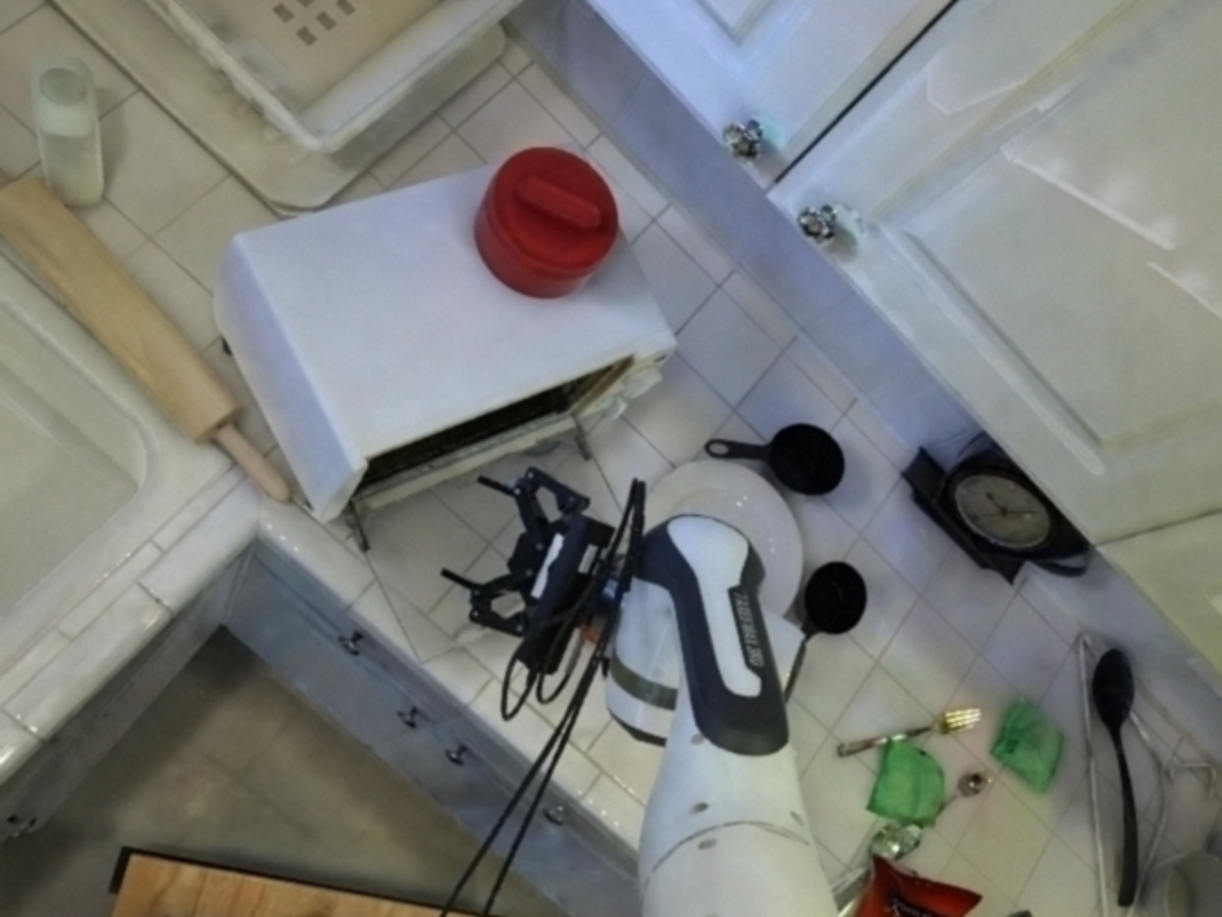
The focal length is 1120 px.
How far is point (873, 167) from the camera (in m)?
0.744
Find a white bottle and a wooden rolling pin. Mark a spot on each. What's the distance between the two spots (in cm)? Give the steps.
White bottle: pixel (65, 93), depth: about 95.7 cm
Wooden rolling pin: pixel (144, 327), depth: about 103.5 cm
Difference in the image plane: about 18.3 cm
Depth difference = 103.5 - 95.7 = 7.8 cm
Straight-line distance = sqrt(difference in the image plane^2 + depth difference^2) = sqrt(18.3^2 + 7.8^2) = 19.9 cm
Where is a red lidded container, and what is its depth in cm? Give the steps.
Pixel: (546, 208)
Edge pixels: (513, 289), (579, 158)
Size in the image = sqrt((579 - 513)^2 + (289 - 158)^2) = 147 px
Real size: about 13.2 cm
Depth = focal length * real size / size in the image = 1120 * 13.2 / 147 = 100.6 cm
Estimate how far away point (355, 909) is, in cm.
119.9
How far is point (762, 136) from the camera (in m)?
0.783
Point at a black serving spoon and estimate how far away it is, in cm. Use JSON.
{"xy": [1115, 705], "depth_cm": 150.9}
